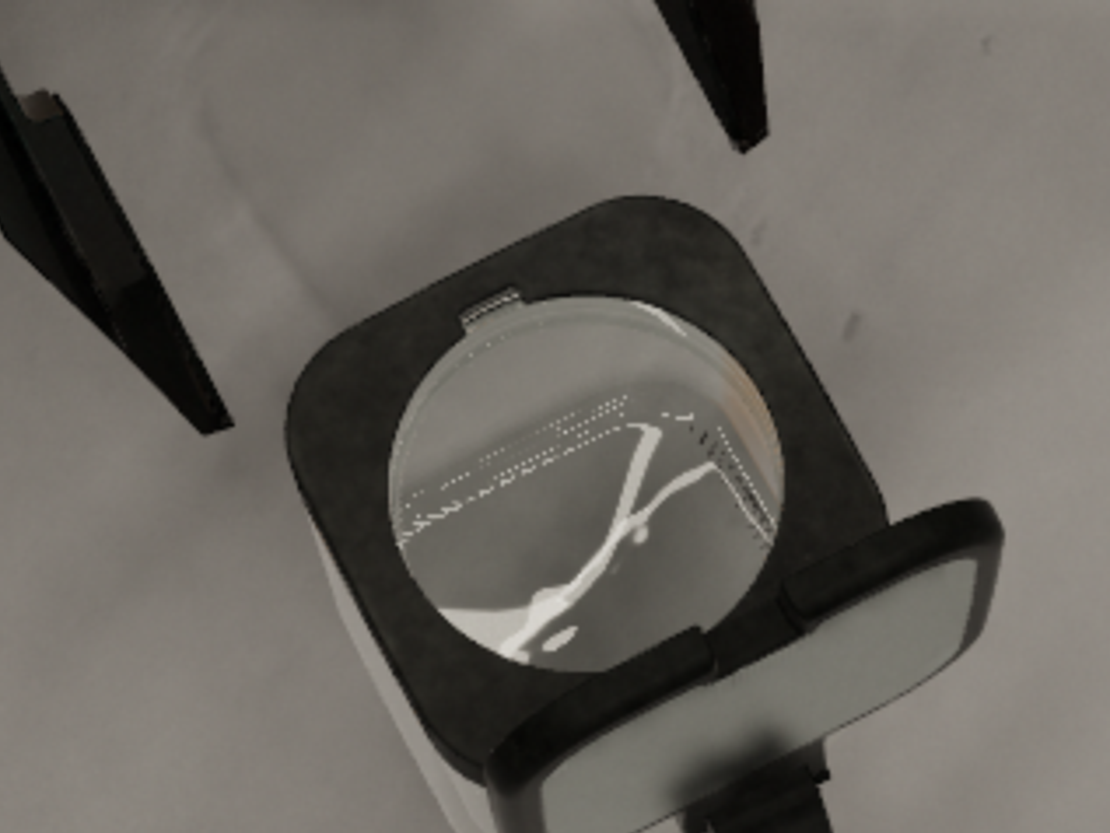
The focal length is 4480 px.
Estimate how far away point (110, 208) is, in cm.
61.6
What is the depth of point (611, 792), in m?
0.59
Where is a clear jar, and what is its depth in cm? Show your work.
Pixel: (526, 523)
Opposite edges: (380, 311), (829, 779)
Size in the image = √((829 - 380)² + (779 - 311)²) = 649 px
Physical size ≈ 9.5 cm
Depth = focal length · physical size / size in the image = 4480 · 9.5 / 649 = 65.6 cm
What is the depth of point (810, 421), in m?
0.65
